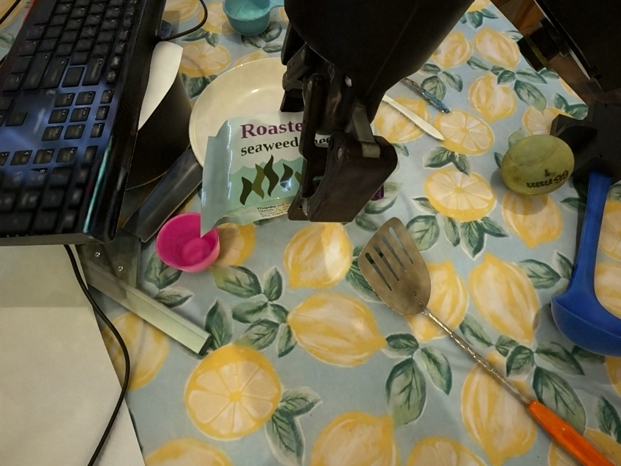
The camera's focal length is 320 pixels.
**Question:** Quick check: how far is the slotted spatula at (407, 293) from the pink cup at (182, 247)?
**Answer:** ~23.7 cm

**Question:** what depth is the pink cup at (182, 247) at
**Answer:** ~34.5 cm

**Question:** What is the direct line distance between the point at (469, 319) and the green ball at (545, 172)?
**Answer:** ~17.1 cm

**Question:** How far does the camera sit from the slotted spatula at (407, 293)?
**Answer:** ~32.1 cm

